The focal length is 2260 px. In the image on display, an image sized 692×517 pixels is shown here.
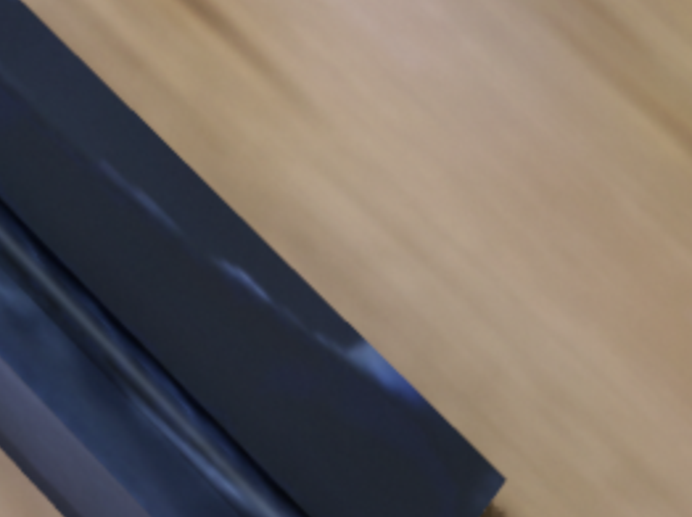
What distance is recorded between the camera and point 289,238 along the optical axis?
0.22 m

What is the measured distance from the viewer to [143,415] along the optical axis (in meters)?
0.19

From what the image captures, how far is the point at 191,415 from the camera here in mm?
187

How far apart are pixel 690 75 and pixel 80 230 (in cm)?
7.6

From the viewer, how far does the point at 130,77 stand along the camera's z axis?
0.22 metres

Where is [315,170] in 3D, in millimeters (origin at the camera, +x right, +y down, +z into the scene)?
(-3, -9, 222)

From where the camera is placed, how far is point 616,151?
23.1cm

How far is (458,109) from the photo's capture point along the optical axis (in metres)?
0.23

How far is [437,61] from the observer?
23.2 centimetres

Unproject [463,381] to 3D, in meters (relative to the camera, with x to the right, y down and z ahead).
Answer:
(0.011, 0.012, 0.214)

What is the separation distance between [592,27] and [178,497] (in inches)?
3.12

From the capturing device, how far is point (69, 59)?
0.632 feet

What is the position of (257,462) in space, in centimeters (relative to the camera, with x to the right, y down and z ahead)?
(-0.7, 1.7, 18.7)

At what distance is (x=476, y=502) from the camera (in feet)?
0.59

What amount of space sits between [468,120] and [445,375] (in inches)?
1.16

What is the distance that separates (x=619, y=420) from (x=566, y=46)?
4.3 centimetres

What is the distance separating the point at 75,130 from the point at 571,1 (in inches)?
2.69
